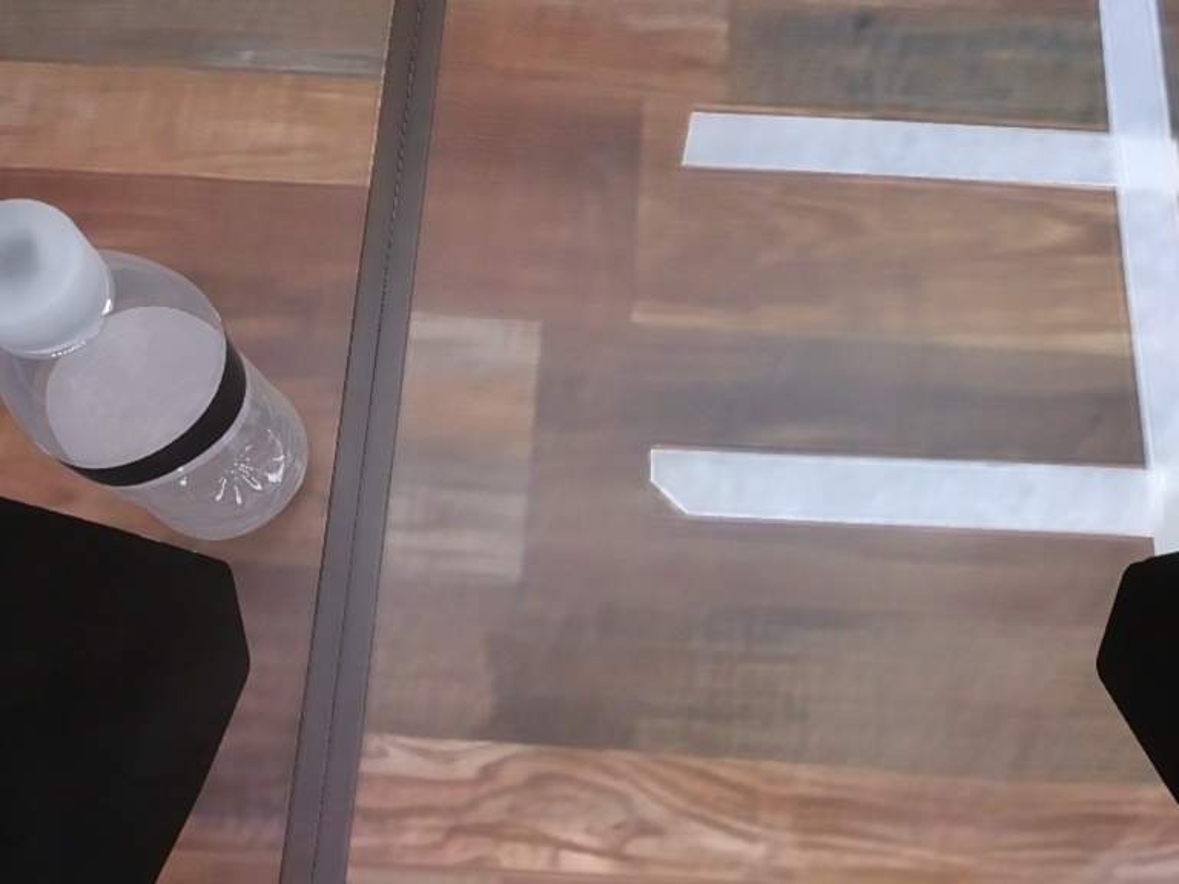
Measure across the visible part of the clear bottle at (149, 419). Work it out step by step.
Real span ≈ 5.5 cm
Opposite edges: (89, 480), (230, 337)
Span in pixels = √((230 − 89)² + (480 − 337)²) = 201 px
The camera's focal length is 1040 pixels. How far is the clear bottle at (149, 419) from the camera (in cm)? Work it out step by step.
Depth = focal length × real span ÷ span in pixels = 1040 × 5.5 ÷ 201 = 28.5 cm
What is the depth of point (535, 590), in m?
0.376
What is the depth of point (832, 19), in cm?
45.2
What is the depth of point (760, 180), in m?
0.428
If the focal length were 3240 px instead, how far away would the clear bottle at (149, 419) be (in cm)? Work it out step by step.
Depth = focal length × real span ÷ span in pixels = 3240 × 5.5 ÷ 201 = 88.7 cm
